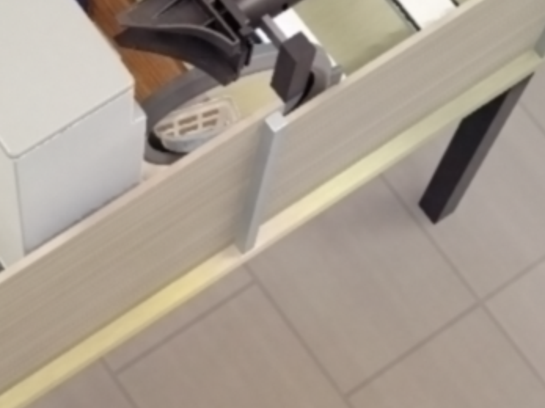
farther from camera: the surface at (x=233, y=388) or the surface at (x=46, y=173)? -> the surface at (x=233, y=388)
Camera distance of the surface at (x=526, y=244)? -> 3.04 meters
Of the surface at (x=511, y=207) and the surface at (x=24, y=27), which one is farther from the camera? -> the surface at (x=511, y=207)
Which has the larger depth value, the surface at (x=371, y=269) or the surface at (x=117, y=101)? -> the surface at (x=371, y=269)
